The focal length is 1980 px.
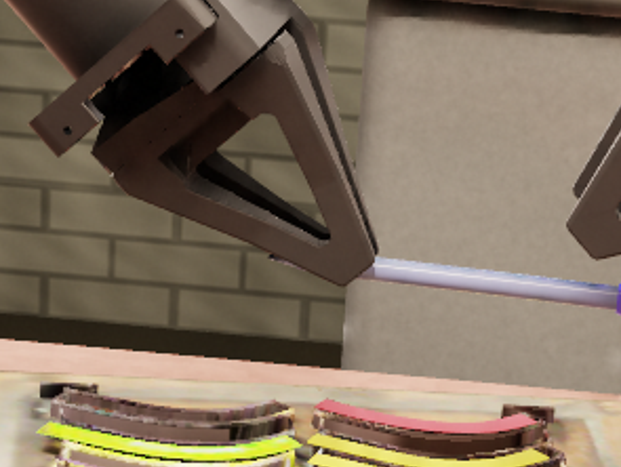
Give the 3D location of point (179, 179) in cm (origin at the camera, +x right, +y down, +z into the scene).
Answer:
(-3.9, -1.6, 60.1)

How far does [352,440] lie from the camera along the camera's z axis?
702 mm

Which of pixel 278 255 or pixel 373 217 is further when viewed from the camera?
pixel 373 217

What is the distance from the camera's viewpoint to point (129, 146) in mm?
598

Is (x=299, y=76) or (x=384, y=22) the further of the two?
(x=384, y=22)

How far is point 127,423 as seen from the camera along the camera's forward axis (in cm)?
71.0

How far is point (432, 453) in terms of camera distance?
0.695 meters

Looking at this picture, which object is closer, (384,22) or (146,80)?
(146,80)

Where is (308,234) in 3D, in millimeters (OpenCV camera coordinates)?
(-1, 0, 618)

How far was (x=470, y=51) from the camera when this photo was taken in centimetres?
102.0

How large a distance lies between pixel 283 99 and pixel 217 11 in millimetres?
39

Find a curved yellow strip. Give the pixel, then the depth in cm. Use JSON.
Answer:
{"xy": [321, 459], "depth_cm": 68.2}

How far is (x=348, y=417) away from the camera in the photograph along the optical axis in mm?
720

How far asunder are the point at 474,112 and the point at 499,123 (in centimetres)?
1.4

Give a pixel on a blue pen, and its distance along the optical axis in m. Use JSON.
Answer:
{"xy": [401, 270], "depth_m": 0.618}

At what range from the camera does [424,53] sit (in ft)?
3.362

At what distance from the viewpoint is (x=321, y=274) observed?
618mm

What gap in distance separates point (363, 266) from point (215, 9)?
101 millimetres

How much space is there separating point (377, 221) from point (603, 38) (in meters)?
0.154
